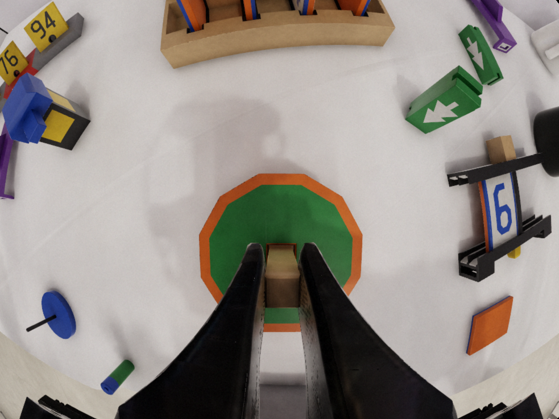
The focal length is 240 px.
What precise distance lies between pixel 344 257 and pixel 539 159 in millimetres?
266

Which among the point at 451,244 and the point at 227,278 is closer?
the point at 227,278

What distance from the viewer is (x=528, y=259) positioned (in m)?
0.178

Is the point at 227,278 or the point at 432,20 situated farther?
the point at 432,20

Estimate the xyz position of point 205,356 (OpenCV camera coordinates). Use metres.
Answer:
(-0.015, 0.030, 0.041)

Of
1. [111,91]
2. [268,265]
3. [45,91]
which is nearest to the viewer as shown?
[268,265]

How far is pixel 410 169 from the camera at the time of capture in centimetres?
17.4

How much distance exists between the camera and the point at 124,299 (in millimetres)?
171

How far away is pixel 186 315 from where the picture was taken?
172 mm

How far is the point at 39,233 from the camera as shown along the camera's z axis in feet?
0.555

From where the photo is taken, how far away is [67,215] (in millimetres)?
170

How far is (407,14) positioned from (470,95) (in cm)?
15.9

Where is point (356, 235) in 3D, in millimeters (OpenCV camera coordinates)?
(42, 14, 127)

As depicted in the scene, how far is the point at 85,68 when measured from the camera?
0.555 ft

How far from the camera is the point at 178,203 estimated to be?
17.2 centimetres

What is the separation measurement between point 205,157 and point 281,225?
0.286 ft

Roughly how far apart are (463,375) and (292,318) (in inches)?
10.06

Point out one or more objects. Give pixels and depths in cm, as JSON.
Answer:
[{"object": "green block", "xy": [454, 87], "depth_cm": 10.6}, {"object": "rectangular tile", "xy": [493, 319], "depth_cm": 16.8}, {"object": "blue disc", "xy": [65, 318], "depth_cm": 16.2}]
